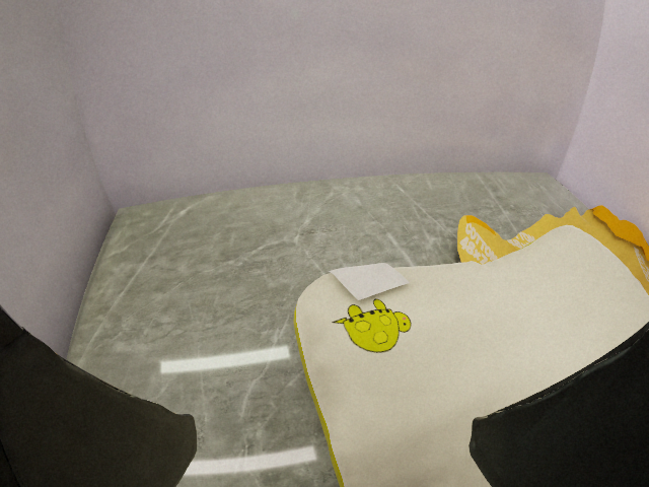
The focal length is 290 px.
lateral delta fingertips to the surface at 563,352
A) left: 19 cm B) right: 19 cm
Answer: B
Which is closest to the gripper fingers — the surface at 436,348 or the surface at 390,257?
A) the surface at 390,257 B) the surface at 436,348
Answer: B
From the fingertips, how far forward (along the gripper axis) is the surface at 563,352?
A) 3 cm B) 7 cm C) 4 cm D) 10 cm
Answer: D
